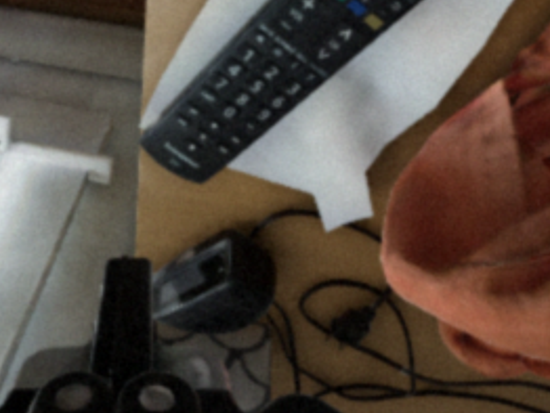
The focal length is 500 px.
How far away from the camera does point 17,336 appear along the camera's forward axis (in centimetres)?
49.8

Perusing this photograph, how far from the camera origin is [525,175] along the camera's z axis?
0.755ft

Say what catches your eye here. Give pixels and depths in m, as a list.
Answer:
- black power cord (362, 319): 0.419 m

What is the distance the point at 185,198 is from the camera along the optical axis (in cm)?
34.3

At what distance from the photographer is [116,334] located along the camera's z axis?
8.7 cm

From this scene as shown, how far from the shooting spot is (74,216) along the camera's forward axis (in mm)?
648

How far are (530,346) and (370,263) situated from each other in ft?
0.60

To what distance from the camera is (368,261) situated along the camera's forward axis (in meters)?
0.39

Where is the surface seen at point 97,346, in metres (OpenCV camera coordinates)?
(-0.031, 0.024, 0.084)

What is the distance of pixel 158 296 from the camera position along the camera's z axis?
15.27 inches

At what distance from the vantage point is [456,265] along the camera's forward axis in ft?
0.71

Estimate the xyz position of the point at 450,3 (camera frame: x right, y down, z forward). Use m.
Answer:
(0.076, -0.097, 0.250)
